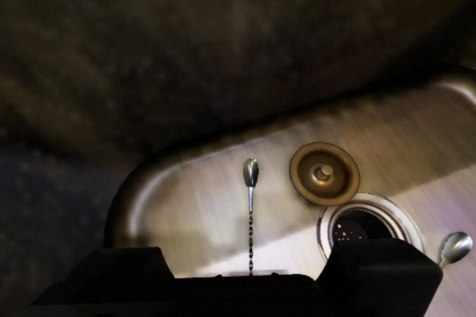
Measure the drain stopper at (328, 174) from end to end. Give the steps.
Physical span ~ 8.2 cm
Endpoints: (289, 174), (359, 174)
Span in the image = 359 - 289 = 70 px
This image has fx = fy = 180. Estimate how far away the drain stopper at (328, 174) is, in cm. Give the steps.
Distance from the camera = focal length * physical span / span in the image = 180 * 8.2 / 70 = 21.1 cm
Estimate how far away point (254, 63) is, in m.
0.16
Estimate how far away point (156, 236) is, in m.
0.20
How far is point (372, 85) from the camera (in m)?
0.24
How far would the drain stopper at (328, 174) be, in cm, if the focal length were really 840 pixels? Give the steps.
Distance from the camera = focal length * physical span / span in the image = 840 * 8.2 / 70 = 98.4 cm
